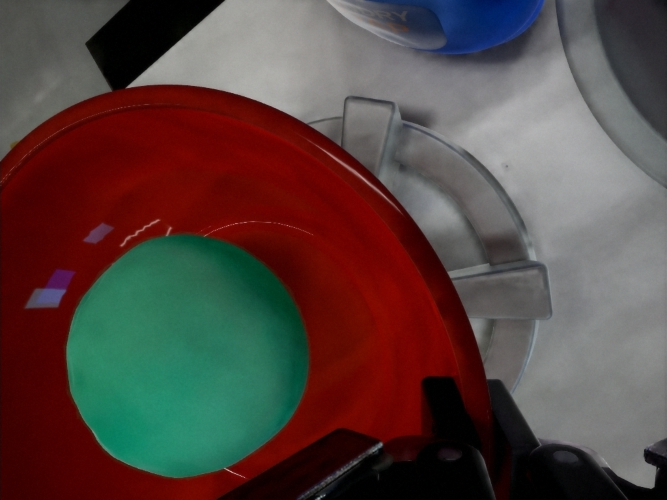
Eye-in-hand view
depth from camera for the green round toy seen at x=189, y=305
~161 mm
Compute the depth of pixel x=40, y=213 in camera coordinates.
~194 mm
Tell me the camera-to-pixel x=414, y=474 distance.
~120 mm
